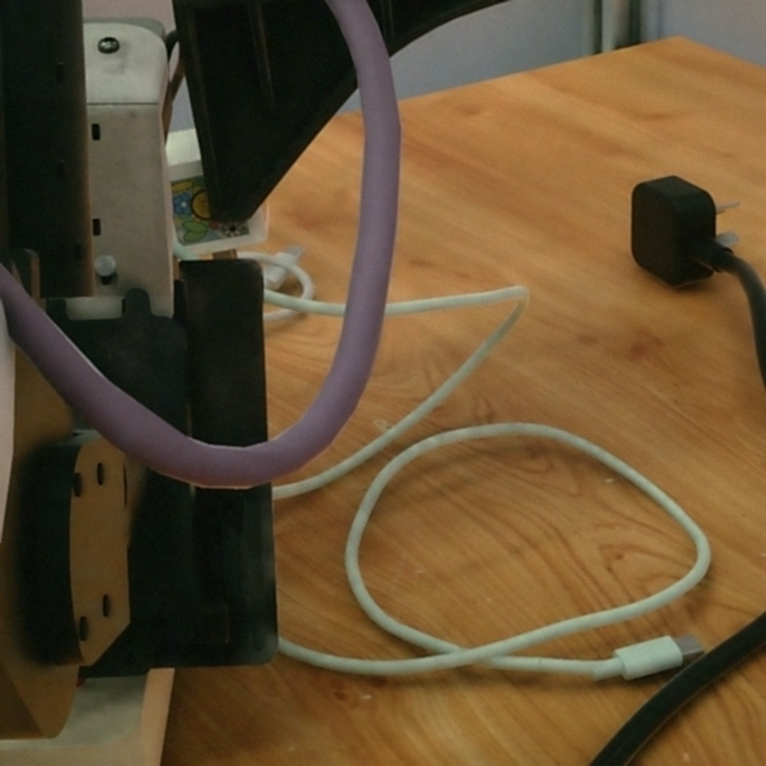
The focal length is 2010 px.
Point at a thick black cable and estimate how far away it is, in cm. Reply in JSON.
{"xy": [641, 724], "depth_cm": 50.6}
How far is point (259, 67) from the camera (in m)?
0.591
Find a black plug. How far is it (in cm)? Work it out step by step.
Location: (684, 246)
Edge pixels: (683, 285), (686, 180)
Size in pixels = √((686 − 683)² + (285 − 180)²) = 105 px
Actual size ≈ 4.0 cm
Depth = focal length × actual size / size in pixels = 2010 × 4.0 / 105 = 76.6 cm
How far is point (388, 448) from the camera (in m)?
0.659
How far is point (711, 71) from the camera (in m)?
0.995
